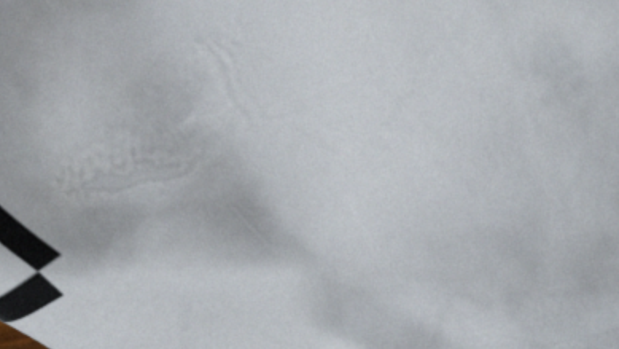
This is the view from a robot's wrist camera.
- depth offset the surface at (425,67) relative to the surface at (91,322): -2.3 centimeters.
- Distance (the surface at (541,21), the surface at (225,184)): 5.7 centimeters.
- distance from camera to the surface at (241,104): 10.7 centimeters.
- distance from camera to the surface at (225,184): 11.2 centimeters.
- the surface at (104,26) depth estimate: 10.4 centimeters.
